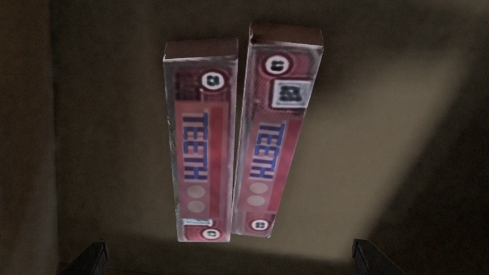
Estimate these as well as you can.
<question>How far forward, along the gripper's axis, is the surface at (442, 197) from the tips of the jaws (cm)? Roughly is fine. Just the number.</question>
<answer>5</answer>
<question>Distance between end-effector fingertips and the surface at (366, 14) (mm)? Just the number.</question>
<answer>69</answer>
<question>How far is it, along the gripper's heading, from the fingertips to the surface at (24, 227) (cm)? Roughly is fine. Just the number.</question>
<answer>2</answer>
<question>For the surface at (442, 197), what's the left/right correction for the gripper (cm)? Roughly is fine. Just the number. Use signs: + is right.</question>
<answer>7</answer>
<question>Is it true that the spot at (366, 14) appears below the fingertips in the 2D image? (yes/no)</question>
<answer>no</answer>
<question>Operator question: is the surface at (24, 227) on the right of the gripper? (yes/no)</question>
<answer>no</answer>
